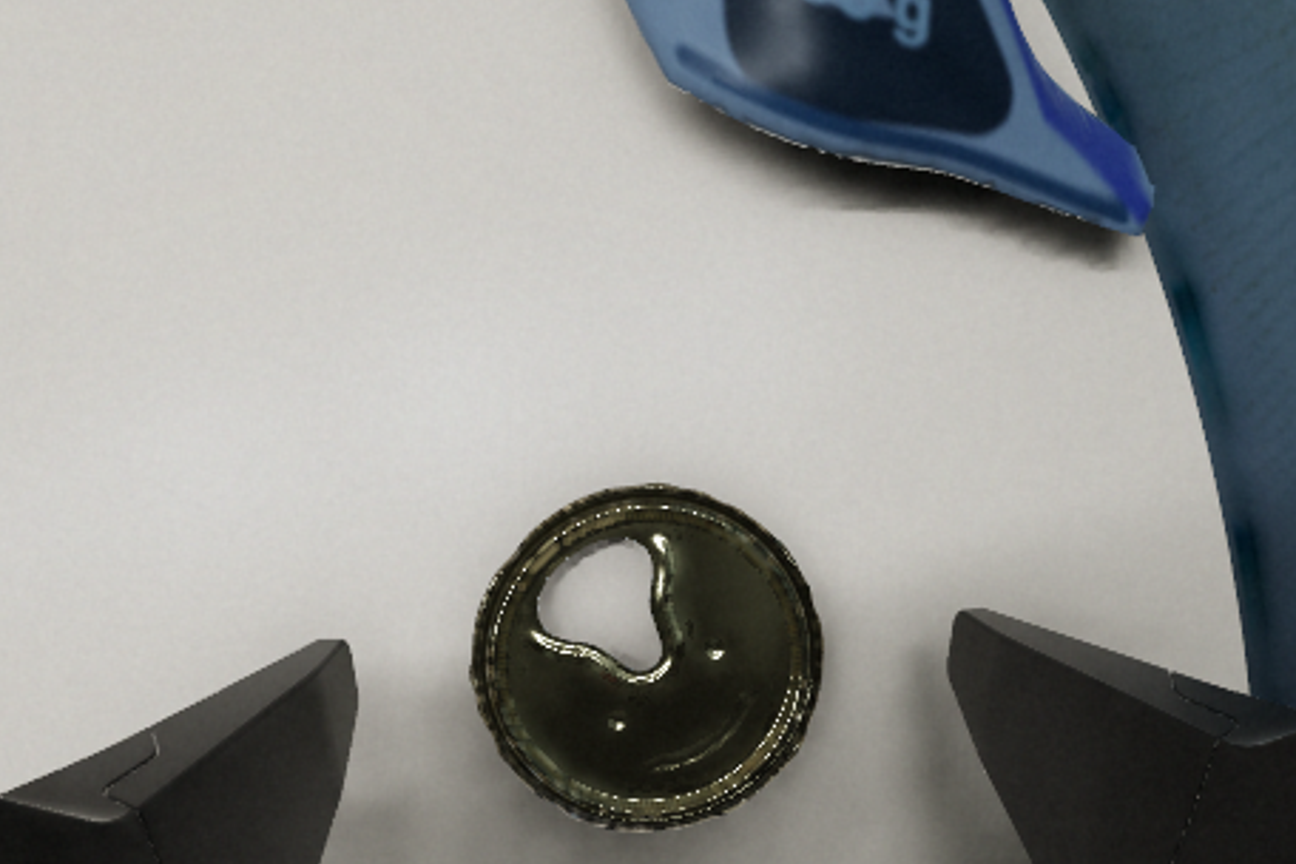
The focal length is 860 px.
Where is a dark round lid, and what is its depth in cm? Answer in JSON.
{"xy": [686, 771], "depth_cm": 12.5}
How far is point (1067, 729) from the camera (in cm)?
8.2
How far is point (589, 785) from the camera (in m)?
0.125
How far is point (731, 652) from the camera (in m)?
0.126
